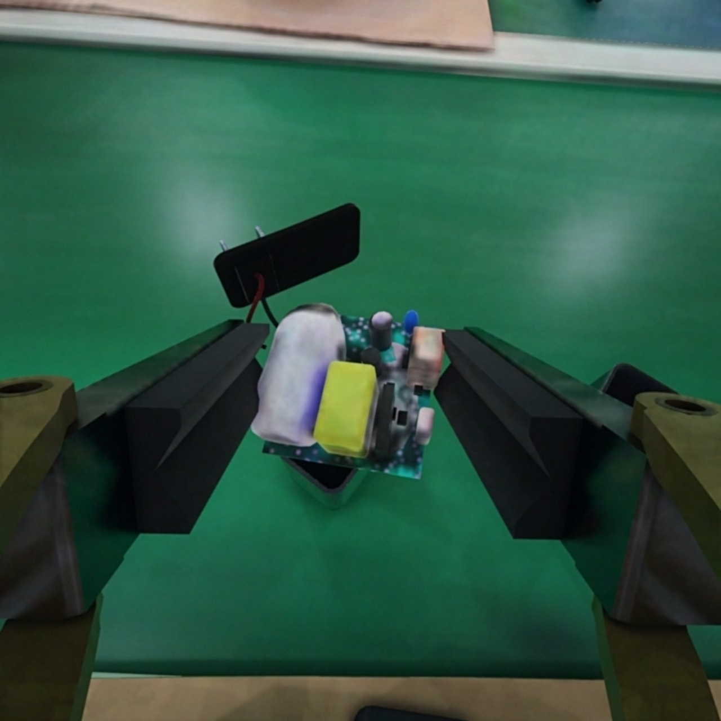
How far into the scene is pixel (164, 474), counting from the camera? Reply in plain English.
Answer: The camera is 63 mm from pixel (164, 474).
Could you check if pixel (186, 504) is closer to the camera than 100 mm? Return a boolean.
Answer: true
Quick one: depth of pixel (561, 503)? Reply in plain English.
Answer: It's about 64 mm away.
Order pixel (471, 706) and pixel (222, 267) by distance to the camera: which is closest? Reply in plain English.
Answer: Pixel (222, 267) is in front.
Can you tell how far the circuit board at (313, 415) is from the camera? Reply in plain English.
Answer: Somewhere near 111 mm.
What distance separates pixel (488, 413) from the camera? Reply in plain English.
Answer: Pixel (488, 413) sits about 91 mm away.
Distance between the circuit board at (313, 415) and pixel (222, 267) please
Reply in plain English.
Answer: Around 53 mm, point to point.
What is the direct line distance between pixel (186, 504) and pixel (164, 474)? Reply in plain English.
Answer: I get 6 mm.
